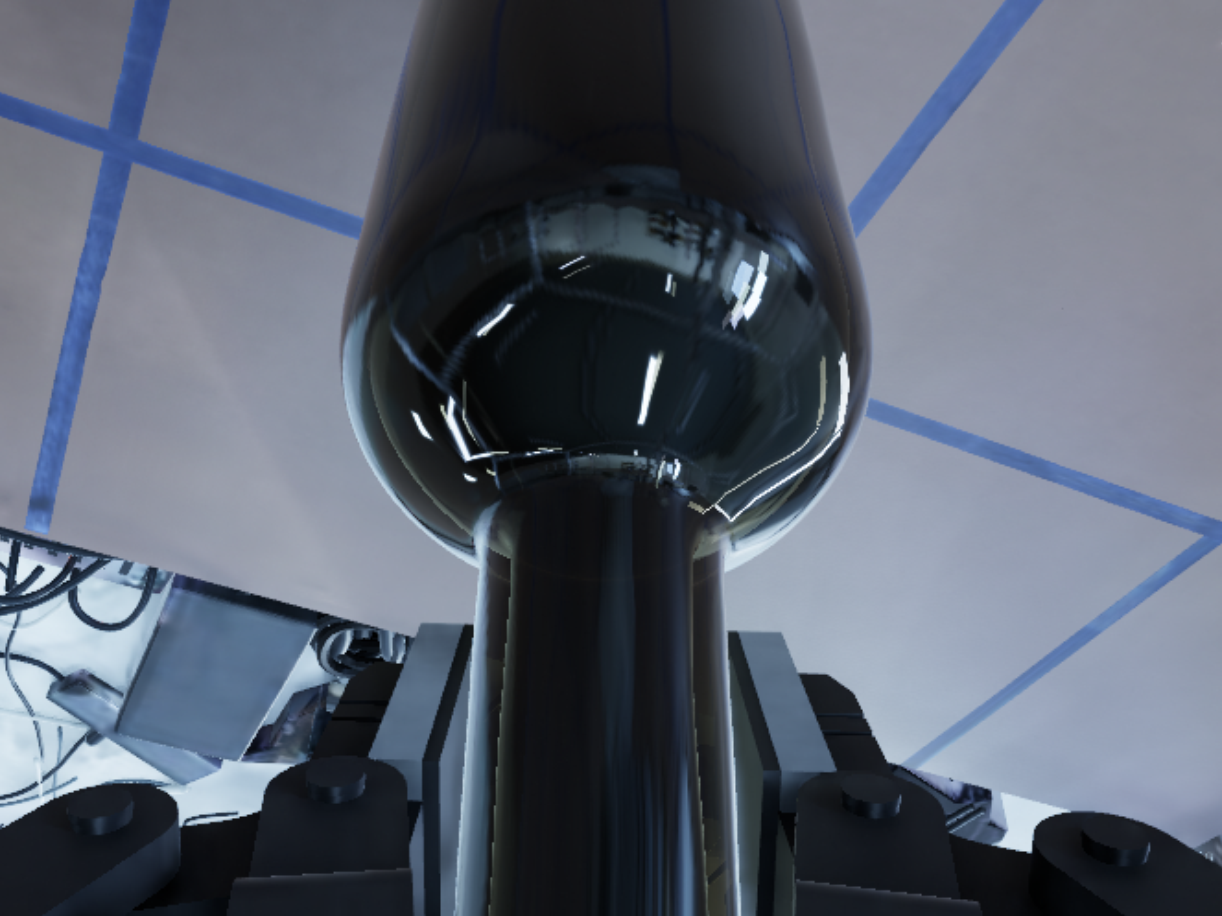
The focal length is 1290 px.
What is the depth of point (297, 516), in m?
0.585
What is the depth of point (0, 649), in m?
0.831
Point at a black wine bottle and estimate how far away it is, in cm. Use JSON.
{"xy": [553, 255], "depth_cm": 14.5}
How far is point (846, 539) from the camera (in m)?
0.581
